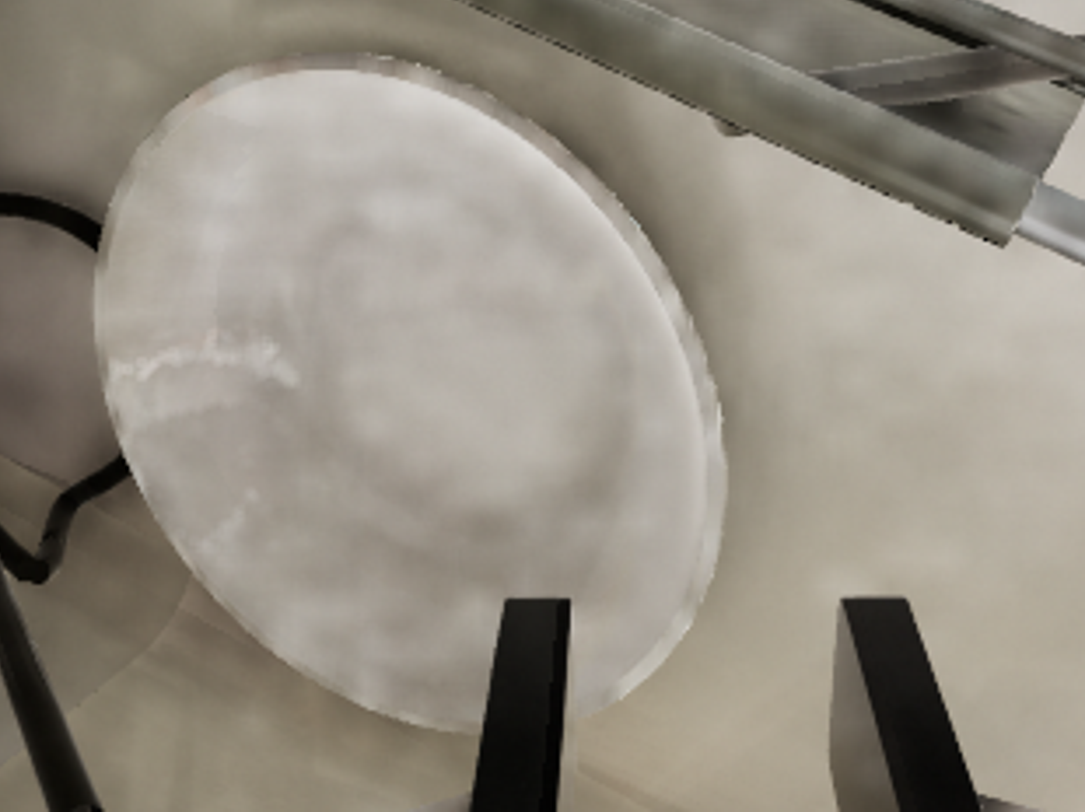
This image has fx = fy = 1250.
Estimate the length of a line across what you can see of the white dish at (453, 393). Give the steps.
True span ≈ 13.6 cm
Edge pixels: (150, 133), (671, 653)
Span in pixels = √((671 − 150)² + (653 − 133)²) = 736 px
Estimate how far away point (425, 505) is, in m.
0.27
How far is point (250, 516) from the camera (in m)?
0.27
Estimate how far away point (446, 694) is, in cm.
25.2
